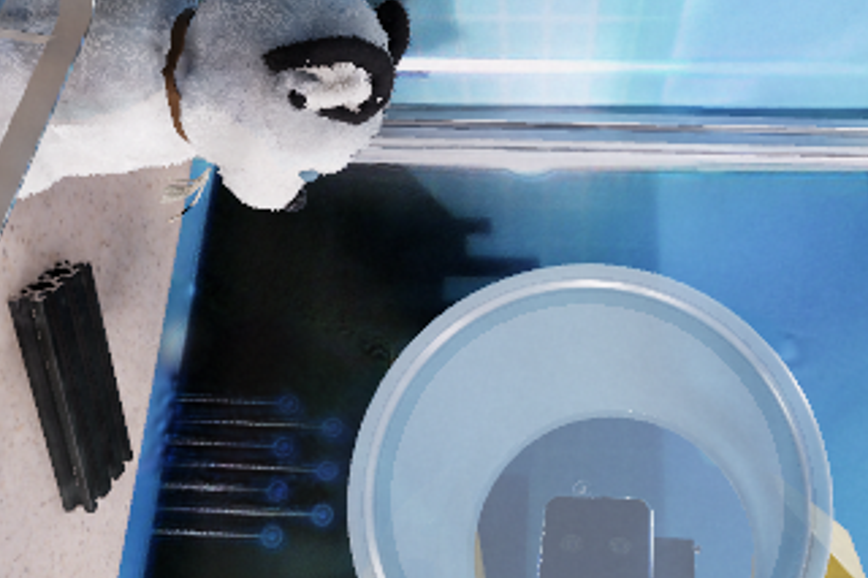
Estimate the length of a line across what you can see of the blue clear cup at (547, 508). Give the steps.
True size: about 6.4 cm
Opposite edges: (347, 508), (832, 508)
Size in the image = 832 - 347 = 485 px
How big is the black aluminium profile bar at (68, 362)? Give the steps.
True size: about 15.1 cm
Opposite edges: (46, 271), (102, 498)
Size in the image = sqrt((102 - 46)^2 + (498 - 271)^2) = 234 px
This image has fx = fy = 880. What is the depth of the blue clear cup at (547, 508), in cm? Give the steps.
Distance = focal length * true size / size in the image = 880 * 6.4 / 485 = 11.6 cm
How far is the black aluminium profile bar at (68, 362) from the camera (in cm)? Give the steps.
Distance = focal length * true size / size in the image = 880 * 15.1 / 234 = 56.8 cm
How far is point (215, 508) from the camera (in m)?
0.72
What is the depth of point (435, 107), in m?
0.80
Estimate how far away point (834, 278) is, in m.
0.78
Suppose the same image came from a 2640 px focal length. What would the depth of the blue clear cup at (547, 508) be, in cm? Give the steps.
Distance = focal length * true size / size in the image = 2640 * 6.4 / 485 = 34.8 cm
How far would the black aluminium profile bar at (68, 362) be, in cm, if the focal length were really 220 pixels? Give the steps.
Distance = focal length * true size / size in the image = 220 * 15.1 / 234 = 14.2 cm
